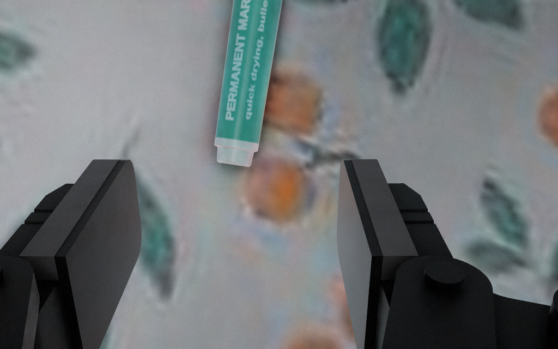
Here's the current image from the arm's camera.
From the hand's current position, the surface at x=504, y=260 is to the right.
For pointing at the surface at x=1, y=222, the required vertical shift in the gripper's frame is down.
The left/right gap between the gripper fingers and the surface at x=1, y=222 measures 3.4in to the left.
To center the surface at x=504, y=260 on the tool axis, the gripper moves 3.5in to the right and 2.3in down.
